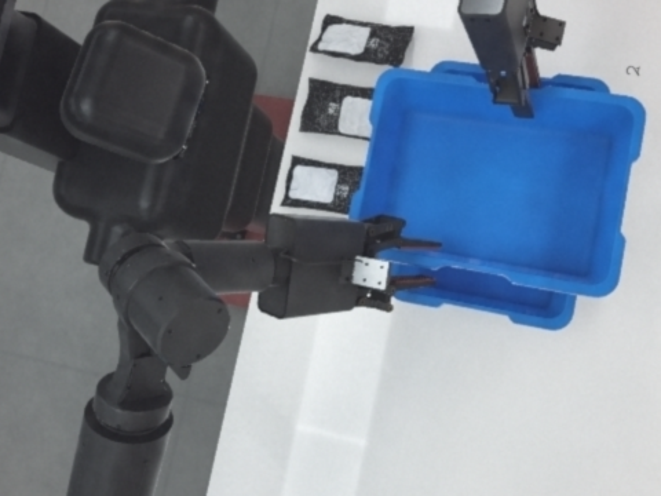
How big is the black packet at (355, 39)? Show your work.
True size: about 13.0 cm
Endpoints: (319, 34), (407, 47)
Apparent size = sqrt((407 - 319)^2 + (47 - 34)^2) = 89 px
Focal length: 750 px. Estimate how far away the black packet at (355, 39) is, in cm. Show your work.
Depth = focal length * true size / apparent size = 750 * 13.0 / 89 = 109.6 cm
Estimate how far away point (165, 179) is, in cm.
103.1
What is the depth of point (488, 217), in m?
0.917
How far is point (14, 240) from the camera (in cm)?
178.5
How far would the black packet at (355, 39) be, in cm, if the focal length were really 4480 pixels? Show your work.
Depth = focal length * true size / apparent size = 4480 * 13.0 / 89 = 654.4 cm
